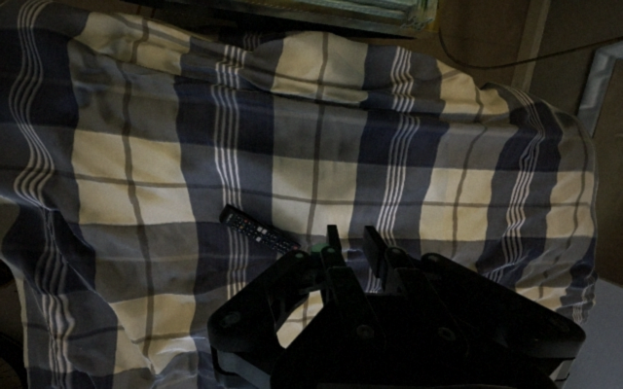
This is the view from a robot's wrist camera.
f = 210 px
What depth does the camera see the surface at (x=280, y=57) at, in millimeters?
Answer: ~378 mm
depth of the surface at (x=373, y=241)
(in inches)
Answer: ~5.6 in
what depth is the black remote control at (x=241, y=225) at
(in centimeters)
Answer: ~41.2 cm
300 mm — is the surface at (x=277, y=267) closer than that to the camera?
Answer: yes
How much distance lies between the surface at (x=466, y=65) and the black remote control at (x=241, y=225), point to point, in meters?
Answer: ~0.529 m
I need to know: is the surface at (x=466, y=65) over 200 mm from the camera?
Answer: yes
